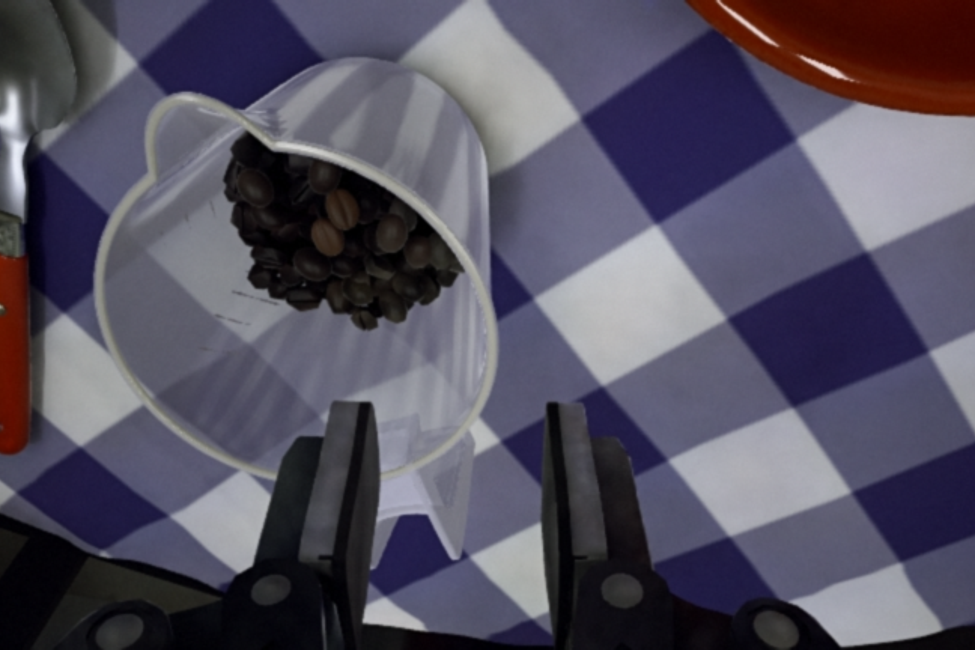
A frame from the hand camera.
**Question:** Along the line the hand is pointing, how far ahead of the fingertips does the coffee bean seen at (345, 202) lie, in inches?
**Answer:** 2.8 in

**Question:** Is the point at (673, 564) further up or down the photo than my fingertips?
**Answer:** Down

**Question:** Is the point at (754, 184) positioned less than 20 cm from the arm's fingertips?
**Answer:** Yes

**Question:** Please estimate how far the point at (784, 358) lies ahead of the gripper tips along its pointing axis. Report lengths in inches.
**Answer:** 4.0 in

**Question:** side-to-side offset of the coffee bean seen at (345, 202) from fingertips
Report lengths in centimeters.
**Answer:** 2.8 cm to the left

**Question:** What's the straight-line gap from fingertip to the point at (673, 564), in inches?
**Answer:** 7.8 in

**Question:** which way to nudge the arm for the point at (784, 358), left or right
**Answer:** Right

